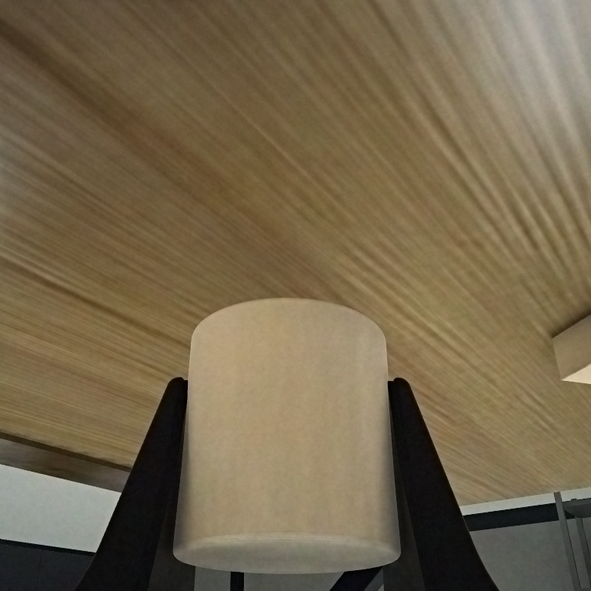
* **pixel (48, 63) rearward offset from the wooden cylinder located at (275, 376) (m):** 0.031
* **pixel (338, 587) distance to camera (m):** 0.465
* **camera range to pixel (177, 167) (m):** 0.136
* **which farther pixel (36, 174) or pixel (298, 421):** pixel (36, 174)
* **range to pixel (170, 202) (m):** 0.146
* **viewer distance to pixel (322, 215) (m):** 0.152
